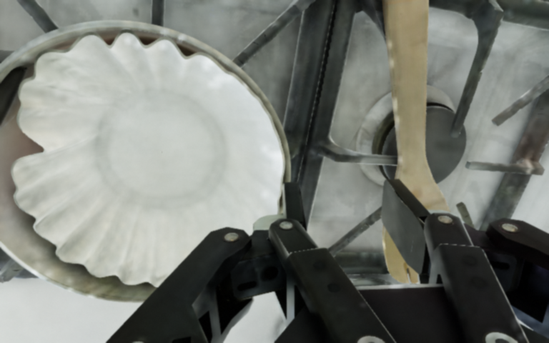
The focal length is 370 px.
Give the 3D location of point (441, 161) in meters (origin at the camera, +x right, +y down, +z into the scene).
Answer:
(0.150, -0.009, 0.334)

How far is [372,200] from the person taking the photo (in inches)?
14.91

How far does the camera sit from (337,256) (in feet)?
1.188

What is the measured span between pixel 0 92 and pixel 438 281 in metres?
0.196

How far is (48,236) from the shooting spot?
0.688 feet

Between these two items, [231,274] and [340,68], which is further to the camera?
[340,68]

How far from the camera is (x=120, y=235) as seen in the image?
24.0 centimetres

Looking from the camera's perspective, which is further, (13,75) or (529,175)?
(529,175)

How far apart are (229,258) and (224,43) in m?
0.216

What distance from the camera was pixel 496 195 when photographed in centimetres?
37.3

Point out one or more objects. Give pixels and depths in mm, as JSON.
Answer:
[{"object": "burner grate", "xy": [305, 73], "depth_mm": 268}]

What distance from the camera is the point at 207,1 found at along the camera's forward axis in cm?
26.9

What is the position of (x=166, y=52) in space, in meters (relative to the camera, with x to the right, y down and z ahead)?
(-0.054, -0.059, 0.184)

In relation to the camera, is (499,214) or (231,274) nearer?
(231,274)

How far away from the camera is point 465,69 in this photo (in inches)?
13.17

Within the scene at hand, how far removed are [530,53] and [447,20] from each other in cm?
9.5

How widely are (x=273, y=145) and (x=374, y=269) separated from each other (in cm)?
22.2

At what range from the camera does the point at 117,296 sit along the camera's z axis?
229 millimetres
